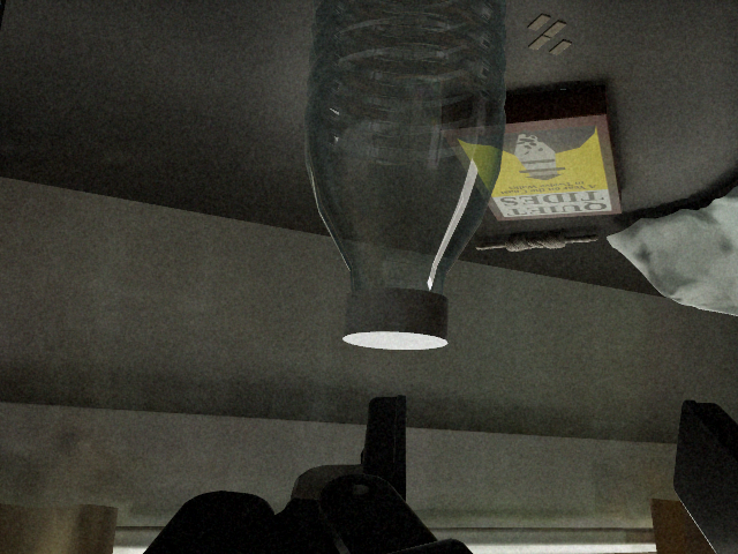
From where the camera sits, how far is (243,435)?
104.1 cm

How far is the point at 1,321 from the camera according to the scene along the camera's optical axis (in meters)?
1.03

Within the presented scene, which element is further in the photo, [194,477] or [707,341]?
[707,341]

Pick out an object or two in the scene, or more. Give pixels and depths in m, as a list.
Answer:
- water bottle (393,84): 0.202 m
- white bag (713,267): 0.657 m
- cord (521,244): 0.758 m

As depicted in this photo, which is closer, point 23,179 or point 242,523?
point 242,523

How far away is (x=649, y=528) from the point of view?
127.6cm

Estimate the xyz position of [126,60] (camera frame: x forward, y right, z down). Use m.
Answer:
(0.472, -0.148, -0.132)

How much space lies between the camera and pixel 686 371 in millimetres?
1473

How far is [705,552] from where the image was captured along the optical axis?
124.1 cm

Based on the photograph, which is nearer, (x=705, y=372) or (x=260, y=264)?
(x=260, y=264)

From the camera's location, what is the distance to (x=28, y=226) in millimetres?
1064

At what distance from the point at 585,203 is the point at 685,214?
0.10 meters

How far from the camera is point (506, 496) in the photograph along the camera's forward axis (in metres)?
1.18

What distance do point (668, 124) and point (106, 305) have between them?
81.8 cm

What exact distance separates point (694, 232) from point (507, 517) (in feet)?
2.19

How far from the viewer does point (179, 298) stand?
1.12 metres

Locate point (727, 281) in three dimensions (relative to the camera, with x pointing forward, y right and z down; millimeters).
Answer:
(659, 314, 4)

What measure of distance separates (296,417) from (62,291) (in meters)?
0.38
